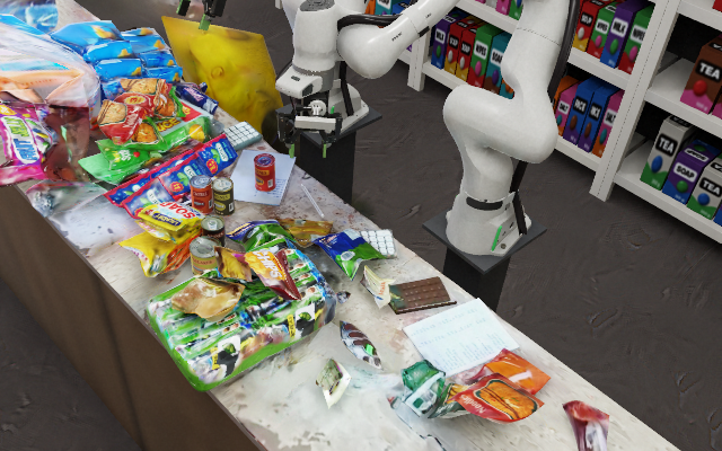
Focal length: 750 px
<question>As seen in the photo, which lies farther from the camera: the red noodle packet at pixel (502, 391) or the red can at pixel (265, 178)?</question>
<answer>The red can.</answer>
<question>Depth reading at the surface at (182, 326) (meters)?</question>
<answer>1.49m.</answer>
<question>Which is more close to camera, the surface at (34, 299) or the surface at (219, 294)?</question>
<answer>The surface at (219, 294).</answer>
<question>Tell me the distance between the camera and the surface at (219, 364). Measure in meters.</question>
<answer>1.44m.</answer>
<question>Find the distance between the red can at pixel (265, 178) and the red noodle packet at pixel (502, 391). Measure in meters.</question>
<answer>0.83m.</answer>
<question>Who's farther from the camera here, the surface at (366, 361) or the surface at (632, 96)?</question>
<answer>The surface at (632, 96).</answer>
<question>Distance of the surface at (249, 265) from the lens (meters)?</question>
<answer>1.53m.</answer>
